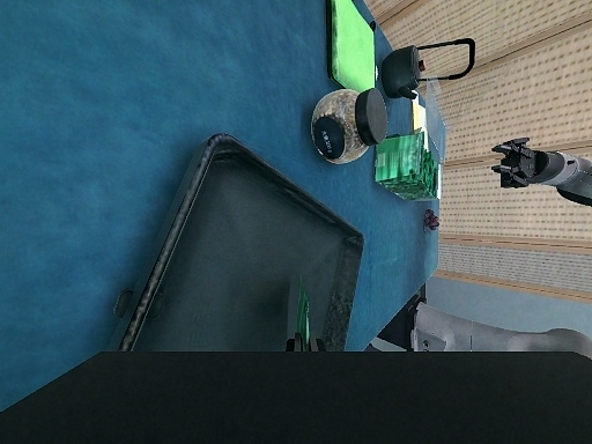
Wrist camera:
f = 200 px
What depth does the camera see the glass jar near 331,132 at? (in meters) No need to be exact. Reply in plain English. The glass jar near 331,132 appears at a camera distance of 0.26 m.
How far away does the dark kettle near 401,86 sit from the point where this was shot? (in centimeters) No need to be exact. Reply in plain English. From the lens, the dark kettle near 401,86 is about 44 cm away.
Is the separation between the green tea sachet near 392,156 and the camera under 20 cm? no
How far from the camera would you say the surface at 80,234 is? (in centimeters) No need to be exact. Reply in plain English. Looking through the camera, the surface at 80,234 is about 13 cm away.
